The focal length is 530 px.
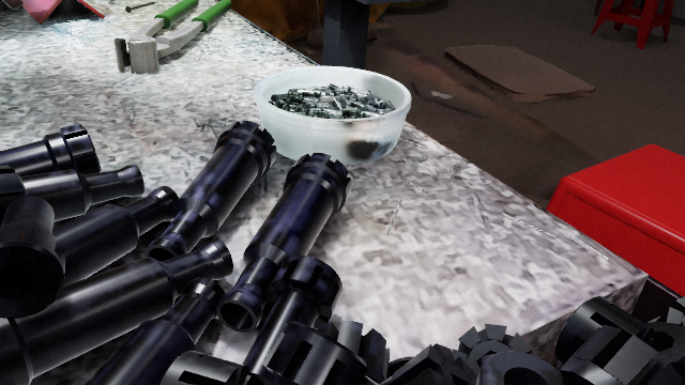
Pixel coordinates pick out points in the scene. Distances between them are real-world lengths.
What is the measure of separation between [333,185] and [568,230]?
9.5 cm

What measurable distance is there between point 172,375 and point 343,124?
136 millimetres

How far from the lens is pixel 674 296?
0.606 feet

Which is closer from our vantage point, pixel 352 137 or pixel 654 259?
pixel 352 137

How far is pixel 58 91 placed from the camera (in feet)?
0.998

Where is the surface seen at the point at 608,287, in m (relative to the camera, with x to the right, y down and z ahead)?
(0.090, 0.032, 0.181)

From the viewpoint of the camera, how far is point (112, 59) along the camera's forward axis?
358 millimetres

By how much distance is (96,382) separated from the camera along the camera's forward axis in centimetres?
11.5

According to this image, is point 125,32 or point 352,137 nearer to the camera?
point 352,137

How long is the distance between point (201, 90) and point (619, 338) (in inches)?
10.43

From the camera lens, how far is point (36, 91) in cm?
30.2

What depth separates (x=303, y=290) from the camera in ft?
0.485

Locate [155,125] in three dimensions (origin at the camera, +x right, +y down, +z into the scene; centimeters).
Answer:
(-9.5, -3.4, 27.2)

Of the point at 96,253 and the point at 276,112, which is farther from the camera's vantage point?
the point at 276,112

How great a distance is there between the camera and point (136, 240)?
0.176 metres

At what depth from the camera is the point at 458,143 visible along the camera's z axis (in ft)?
6.701

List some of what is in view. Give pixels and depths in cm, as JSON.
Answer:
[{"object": "green handled pliers", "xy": [147, 54], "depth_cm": 33.0}]

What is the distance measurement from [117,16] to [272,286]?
392mm
